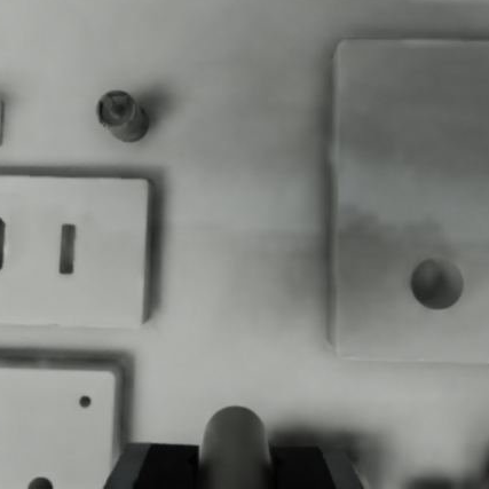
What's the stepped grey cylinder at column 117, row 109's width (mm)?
About 13mm.
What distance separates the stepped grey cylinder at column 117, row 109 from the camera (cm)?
The camera is 11.9cm from the stepped grey cylinder at column 117, row 109.
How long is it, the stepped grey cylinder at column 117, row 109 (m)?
0.019m end to end.
